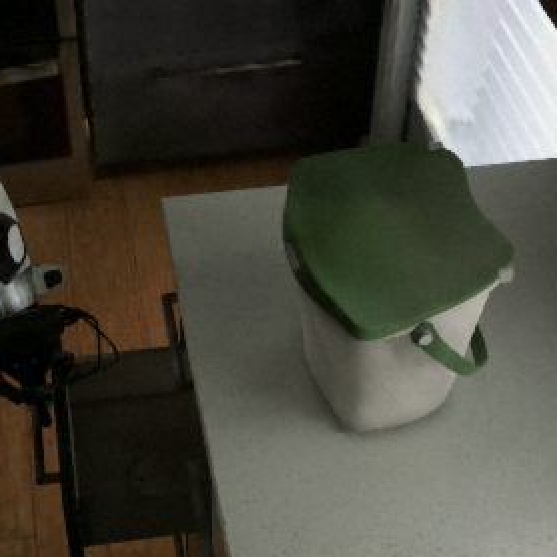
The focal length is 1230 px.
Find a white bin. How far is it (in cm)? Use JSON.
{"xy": [427, 259], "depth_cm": 128.2}
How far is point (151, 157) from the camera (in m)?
3.044
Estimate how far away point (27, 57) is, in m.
2.706
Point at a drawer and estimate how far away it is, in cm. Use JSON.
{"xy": [257, 79], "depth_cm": 293.7}
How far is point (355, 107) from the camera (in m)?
3.051
